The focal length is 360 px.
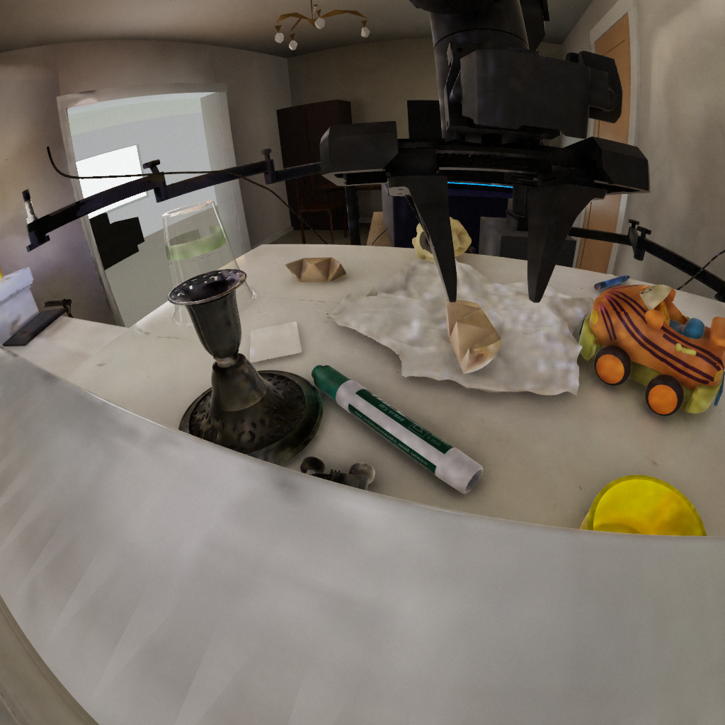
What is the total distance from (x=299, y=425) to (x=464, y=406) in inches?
3.82

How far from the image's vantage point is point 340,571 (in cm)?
6.5

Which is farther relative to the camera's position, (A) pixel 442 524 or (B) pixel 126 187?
(B) pixel 126 187

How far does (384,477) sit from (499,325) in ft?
0.53

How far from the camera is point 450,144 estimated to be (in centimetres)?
16.6

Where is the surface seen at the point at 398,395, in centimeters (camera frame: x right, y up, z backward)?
(2.3, -2.0, -22.0)

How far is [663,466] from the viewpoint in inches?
5.77

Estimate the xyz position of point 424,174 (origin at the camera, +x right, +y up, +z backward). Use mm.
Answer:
(31, 94, -160)

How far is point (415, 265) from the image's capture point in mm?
372

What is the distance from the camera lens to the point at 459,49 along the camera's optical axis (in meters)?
0.12

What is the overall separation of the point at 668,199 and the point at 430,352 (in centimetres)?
162.8

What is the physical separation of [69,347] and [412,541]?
111.2cm

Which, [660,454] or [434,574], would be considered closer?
[434,574]

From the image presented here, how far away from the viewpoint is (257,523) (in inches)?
2.96

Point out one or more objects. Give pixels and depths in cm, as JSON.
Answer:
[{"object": "white flat rectangle", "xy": [285, 341], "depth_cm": 27.7}, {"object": "black candlestick", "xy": [217, 302], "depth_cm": 15.4}, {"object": "green white marker", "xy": [369, 410], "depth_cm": 18.8}, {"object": "light brown angular block", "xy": [477, 332], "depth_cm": 21.7}, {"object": "orange tiger toy car", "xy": [689, 351], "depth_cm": 15.7}]

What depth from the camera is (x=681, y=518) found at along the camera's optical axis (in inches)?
3.78

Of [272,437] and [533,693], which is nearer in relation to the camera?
[533,693]

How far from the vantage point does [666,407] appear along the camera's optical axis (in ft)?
0.55
